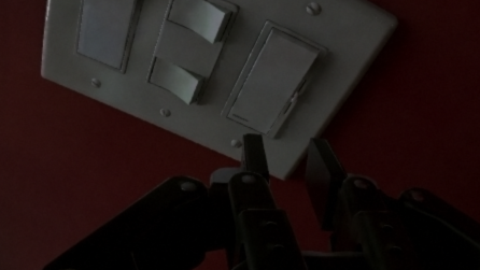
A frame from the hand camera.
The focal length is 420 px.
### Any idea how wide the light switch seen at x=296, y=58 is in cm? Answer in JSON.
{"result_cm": 2.4}

